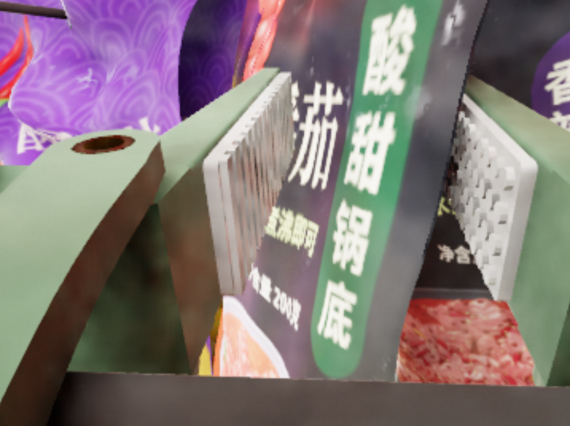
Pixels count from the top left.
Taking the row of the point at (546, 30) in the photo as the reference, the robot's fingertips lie below it.
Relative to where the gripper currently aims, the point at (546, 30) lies 6.4 centimeters right and 1.7 centimeters up.
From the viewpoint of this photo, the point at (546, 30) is 15.1 centimeters away.
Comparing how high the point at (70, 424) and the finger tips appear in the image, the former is lower.
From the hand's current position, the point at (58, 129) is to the left.
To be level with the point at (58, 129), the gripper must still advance 9.9 centimeters.
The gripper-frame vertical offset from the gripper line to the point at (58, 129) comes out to 3.7 centimeters down.
